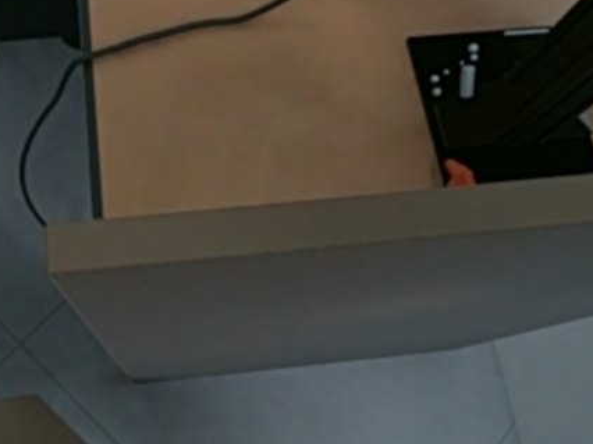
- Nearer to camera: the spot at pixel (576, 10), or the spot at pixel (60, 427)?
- the spot at pixel (576, 10)
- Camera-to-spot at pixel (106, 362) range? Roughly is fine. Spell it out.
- one hundred twenty-nine centimetres
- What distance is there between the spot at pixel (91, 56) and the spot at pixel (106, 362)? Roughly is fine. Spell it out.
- eighty-two centimetres
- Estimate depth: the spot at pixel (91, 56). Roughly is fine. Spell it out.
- sixty-seven centimetres
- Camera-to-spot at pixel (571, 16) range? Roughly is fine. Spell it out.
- sixty centimetres
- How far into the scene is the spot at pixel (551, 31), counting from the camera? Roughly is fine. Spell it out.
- sixty-three centimetres
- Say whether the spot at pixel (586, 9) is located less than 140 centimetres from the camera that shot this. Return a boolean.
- true
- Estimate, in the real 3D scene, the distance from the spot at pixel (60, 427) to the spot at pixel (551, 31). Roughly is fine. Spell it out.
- one hundred three centimetres
